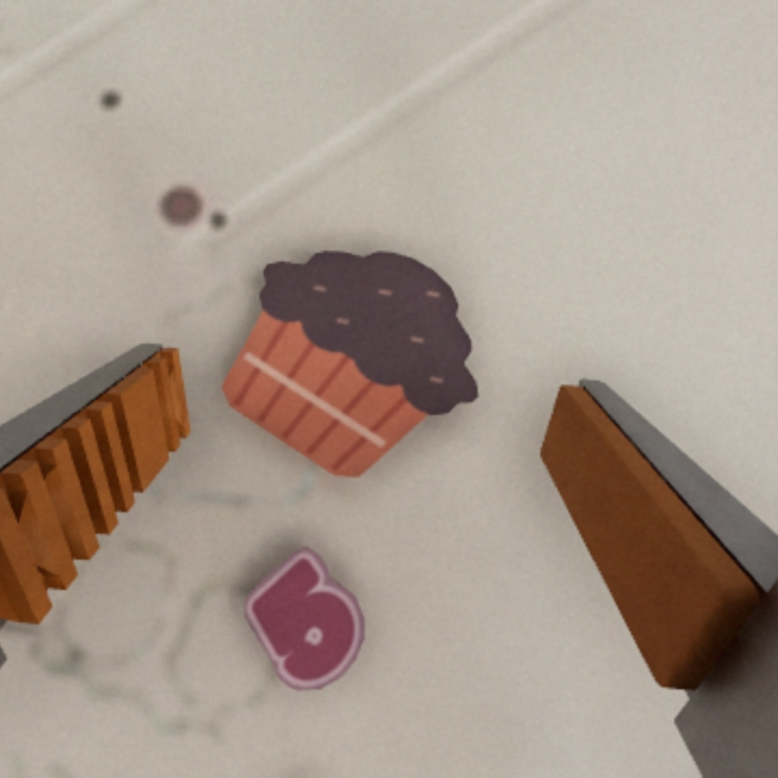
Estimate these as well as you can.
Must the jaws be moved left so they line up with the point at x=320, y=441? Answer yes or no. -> Yes
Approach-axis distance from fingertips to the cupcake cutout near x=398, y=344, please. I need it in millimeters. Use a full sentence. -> The forward offset of the cupcake cutout near x=398, y=344 from the gripper's fingertips along the gripper's pointing direction is 21 mm.
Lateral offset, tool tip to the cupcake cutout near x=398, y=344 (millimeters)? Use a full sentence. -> Measured sideways from the fingers, the position of the cupcake cutout near x=398, y=344 is 5 mm right.
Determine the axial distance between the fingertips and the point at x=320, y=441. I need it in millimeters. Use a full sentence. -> The axial distance from the jaws to the point at x=320, y=441 is 10 mm.
